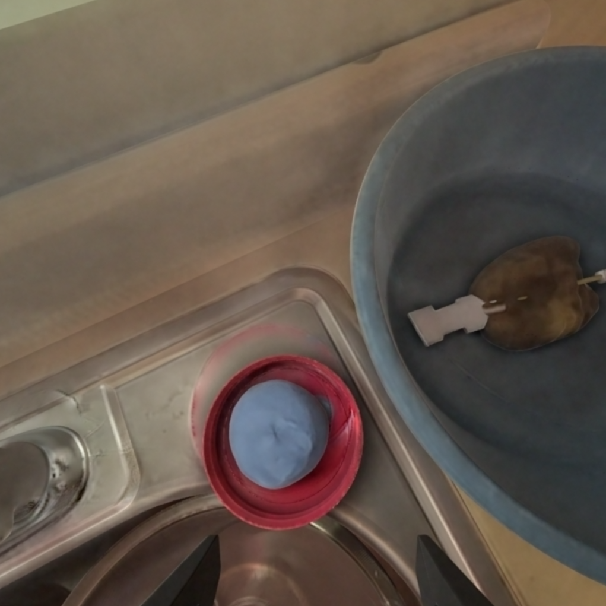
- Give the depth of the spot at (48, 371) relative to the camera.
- It's about 199 mm away.
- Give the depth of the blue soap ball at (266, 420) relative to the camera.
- It's about 155 mm away.
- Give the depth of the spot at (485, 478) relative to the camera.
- It's about 94 mm away.
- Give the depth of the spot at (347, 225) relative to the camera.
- It's about 213 mm away.
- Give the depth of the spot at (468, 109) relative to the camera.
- It's about 153 mm away.
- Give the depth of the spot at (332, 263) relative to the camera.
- It's about 205 mm away.
